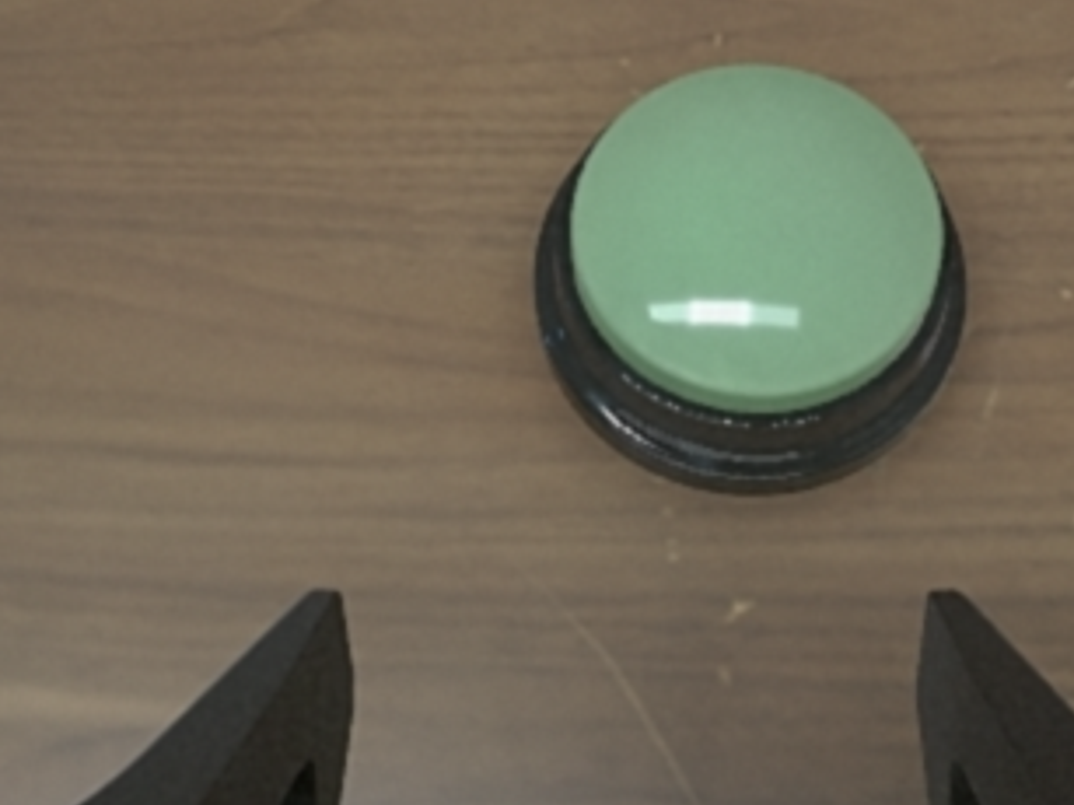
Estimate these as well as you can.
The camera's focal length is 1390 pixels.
The true width of the green button is 83 mm.
